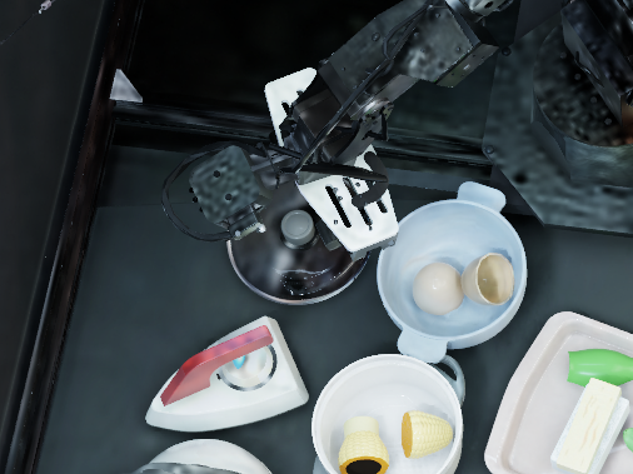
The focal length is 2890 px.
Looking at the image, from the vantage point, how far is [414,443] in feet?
7.384

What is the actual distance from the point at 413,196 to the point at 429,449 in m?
0.231

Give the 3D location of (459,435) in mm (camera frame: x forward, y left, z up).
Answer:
(2222, -110, -153)

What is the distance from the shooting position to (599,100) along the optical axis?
226.2 cm

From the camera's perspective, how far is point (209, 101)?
243.6cm

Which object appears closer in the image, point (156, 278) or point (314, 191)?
point (314, 191)

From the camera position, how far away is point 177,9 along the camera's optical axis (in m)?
2.476

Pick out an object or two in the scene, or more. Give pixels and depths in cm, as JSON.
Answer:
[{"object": "yellow block", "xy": [606, 403], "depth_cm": 224.1}]

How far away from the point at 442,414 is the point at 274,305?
17.0cm

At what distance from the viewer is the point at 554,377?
229.2cm

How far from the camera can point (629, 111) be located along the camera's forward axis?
2.232 meters

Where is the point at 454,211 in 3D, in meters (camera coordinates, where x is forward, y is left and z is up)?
(2.322, -0.111, 0.020)

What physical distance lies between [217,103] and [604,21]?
1.274ft

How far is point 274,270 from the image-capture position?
7.710 ft

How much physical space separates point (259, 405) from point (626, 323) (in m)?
0.299

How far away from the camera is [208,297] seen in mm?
2363

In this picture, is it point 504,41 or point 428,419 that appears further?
point 504,41
